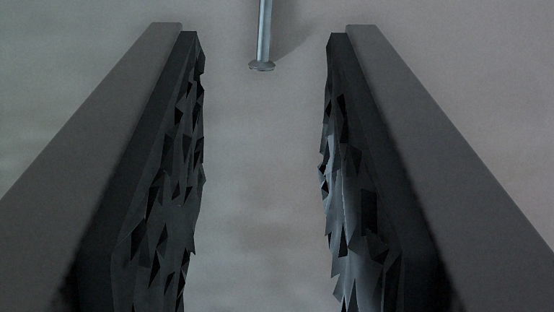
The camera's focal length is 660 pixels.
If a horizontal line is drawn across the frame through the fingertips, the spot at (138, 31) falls above it.
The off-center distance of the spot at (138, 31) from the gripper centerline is 2.1 cm left.
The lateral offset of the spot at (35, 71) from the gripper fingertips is 3.9 cm left.
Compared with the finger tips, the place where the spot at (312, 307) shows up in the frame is lower.
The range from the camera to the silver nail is 10.6 cm.
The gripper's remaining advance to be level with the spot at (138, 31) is 2.6 cm.
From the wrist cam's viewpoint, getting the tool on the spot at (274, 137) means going down.
